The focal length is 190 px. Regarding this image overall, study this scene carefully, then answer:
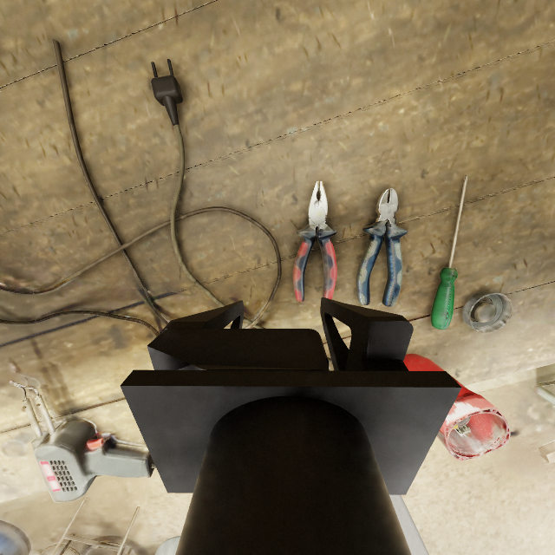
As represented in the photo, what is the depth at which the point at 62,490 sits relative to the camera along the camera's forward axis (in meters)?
0.312

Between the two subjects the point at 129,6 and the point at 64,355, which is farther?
the point at 64,355

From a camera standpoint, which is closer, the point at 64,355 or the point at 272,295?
the point at 272,295

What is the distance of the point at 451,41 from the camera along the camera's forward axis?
22.5cm

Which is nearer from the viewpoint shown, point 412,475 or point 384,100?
point 412,475

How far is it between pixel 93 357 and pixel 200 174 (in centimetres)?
34.2

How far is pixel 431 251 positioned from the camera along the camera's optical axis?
0.279m

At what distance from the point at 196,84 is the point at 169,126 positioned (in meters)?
0.059

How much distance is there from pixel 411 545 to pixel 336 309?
61.2cm

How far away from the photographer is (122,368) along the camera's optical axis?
321 millimetres

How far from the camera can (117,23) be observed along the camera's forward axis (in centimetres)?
22.2

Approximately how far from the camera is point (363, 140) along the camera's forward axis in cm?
24.8

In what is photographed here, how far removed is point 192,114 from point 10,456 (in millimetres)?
684

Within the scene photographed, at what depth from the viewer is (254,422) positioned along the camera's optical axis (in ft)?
0.175

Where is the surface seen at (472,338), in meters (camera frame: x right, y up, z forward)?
(0.315, -0.099, 0.309)

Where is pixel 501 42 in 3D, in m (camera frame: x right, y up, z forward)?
(0.264, 0.277, 0.226)

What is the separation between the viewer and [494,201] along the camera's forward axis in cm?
26.4
